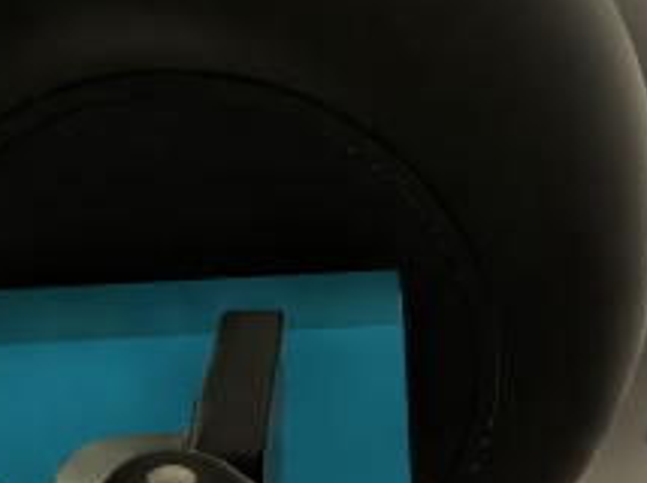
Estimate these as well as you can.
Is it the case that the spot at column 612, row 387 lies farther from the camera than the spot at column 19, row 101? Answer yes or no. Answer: yes
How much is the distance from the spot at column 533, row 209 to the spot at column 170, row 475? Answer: Roughly 4.2 in.
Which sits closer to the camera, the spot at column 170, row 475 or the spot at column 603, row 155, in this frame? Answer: The closer one is the spot at column 170, row 475.
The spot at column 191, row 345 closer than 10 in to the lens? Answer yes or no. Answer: yes
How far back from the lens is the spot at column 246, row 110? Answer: Estimated at 7.8 in.
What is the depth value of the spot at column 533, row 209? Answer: Roughly 8.2 in.
